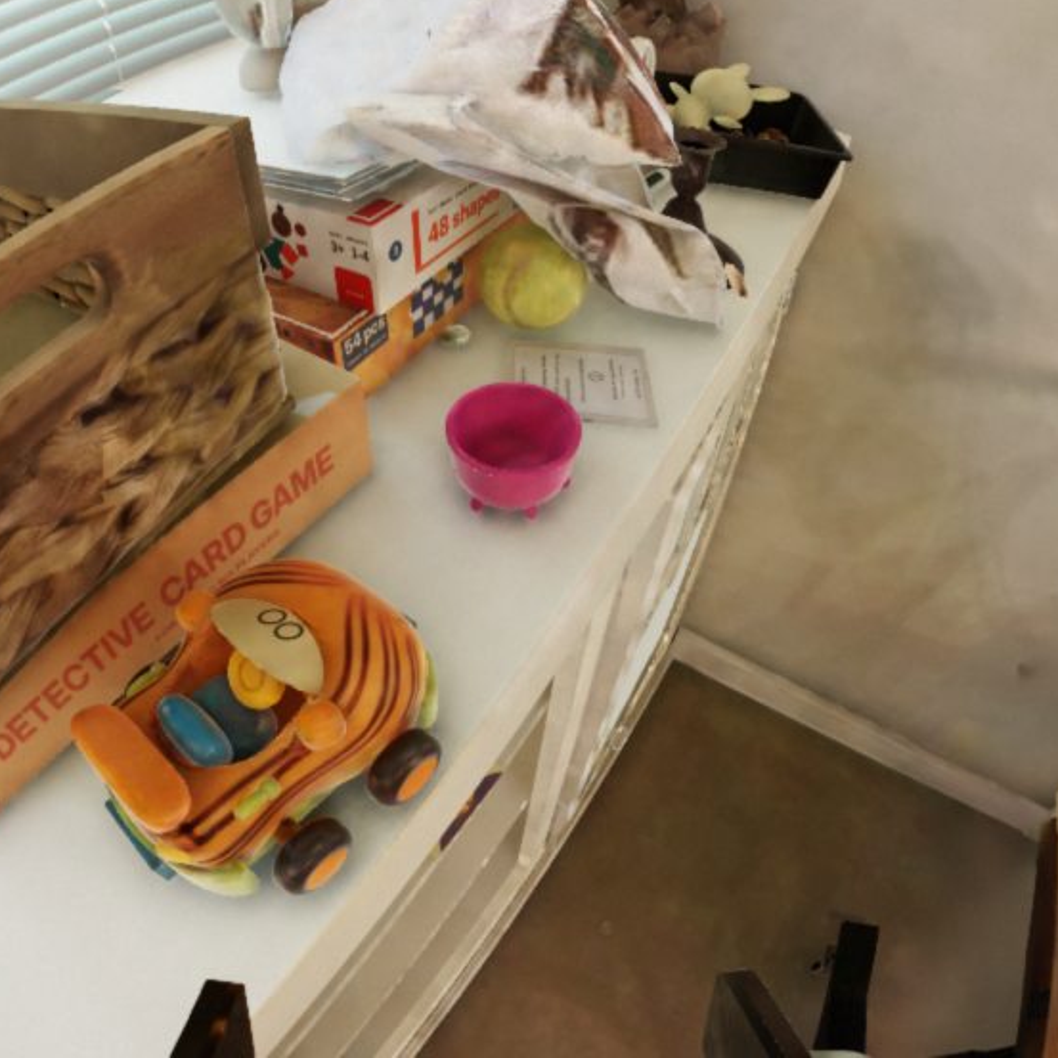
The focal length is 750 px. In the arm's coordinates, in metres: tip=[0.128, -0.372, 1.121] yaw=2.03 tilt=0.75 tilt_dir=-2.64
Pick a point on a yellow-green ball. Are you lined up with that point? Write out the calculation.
Yellow-green ball: pixel (513, 270)
Going straight down, the gripper lands at: (467, 1035)
Gap right in the image ≈ 0.029 m
Gap up in the image ≈ 0.327 m
Image right, in the arm's axes = (cos(yaw), sin(yaw)) = (cos(2.03), sin(2.03)) = (-0.443, 0.896)
Image up, in the arm's axes = (-sin(yaw), cos(yaw)) = (-0.896, -0.443)
Move = gap right · image right + gap up · image up = 0.029 · (-0.443, 0.896) + 0.327 · (-0.896, -0.443) = (-0.306, -0.119) m
Target = tip + move = (0.128, -0.372) + (-0.306, -0.119) = (-0.178, -0.491) m
Length of the move = √((-0.306)² + (-0.119)²) = 0.328 m
Lined up (within 0.02 m)? 0.328 ≥ 0.02, so no
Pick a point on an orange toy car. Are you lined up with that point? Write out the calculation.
Orange toy car: pixel (184, 793)
Going straight down, the gripper lands at: (467, 1035)
Gap right in the image ≈ -0.080 m
Gap up in the image ≈ 0.052 m
Image right, in the arm's axes = (cos(yaw), sin(yaw)) = (cos(2.03), sin(2.03)) = (-0.443, 0.896)
Image up, in the arm's axes = (-sin(yaw), cos(yaw)) = (-0.896, -0.443)
Move = gap right · image right + gap up · image up = -0.080 · (-0.443, 0.896) + 0.052 · (-0.896, -0.443) = (-0.011, -0.095) m
Target = tip + move = (0.128, -0.372) + (-0.011, -0.095) = (0.117, -0.467) m
Length of the move = √((-0.011)² + (-0.095)²) = 0.096 m
Lined up (within 0.02 m)? 0.096 ≥ 0.02, so no
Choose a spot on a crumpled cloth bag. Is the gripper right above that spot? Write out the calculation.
Crumpled cloth bag: pixel (507, 54)
Going straight down, the gripper lands at: (467, 1035)
Gap right in the image ≈ 0.023 m
Gap up in the image ≈ 0.318 m
Image right, in the arm's axes = (cos(yaw), sin(yaw)) = (cos(2.03), sin(2.03)) = (-0.443, 0.896)
Image up, in the arm's axes = (-sin(yaw), cos(yaw)) = (-0.896, -0.443)
Move = gap right · image right + gap up · image up = 0.023 · (-0.443, 0.896) + 0.318 · (-0.896, -0.443) = (-0.295, -0.120) m
Target = tip + move = (0.128, -0.372) + (-0.295, -0.120) = (-0.167, -0.492) m
Length of the move = √((-0.295)² + (-0.120)²) = 0.318 m
Lined up (within 0.02 m)? 0.318 ≥ 0.02, so no
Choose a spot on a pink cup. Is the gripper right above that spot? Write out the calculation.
Pink cup: pixel (538, 440)
Going straight down, the gripper lands at: (467, 1035)
Gap right in the image ≈ 0.036 m
Gap up in the image ≈ 0.239 m
Image right, in the arm's axes = (cos(yaw), sin(yaw)) = (cos(2.03), sin(2.03)) = (-0.443, 0.896)
Image up, in the arm's axes = (-sin(yaw), cos(yaw)) = (-0.896, -0.443)
Move = gap right · image right + gap up · image up = 0.036 · (-0.443, 0.896) + 0.239 · (-0.896, -0.443) = (-0.230, -0.074) m
Target = tip + move = (0.128, -0.372) + (-0.230, -0.074) = (-0.102, -0.446) m
Length of the move = √((-0.230)² + (-0.074)²) = 0.242 m
Lined up (within 0.02 m)? 0.242 ≥ 0.02, so no
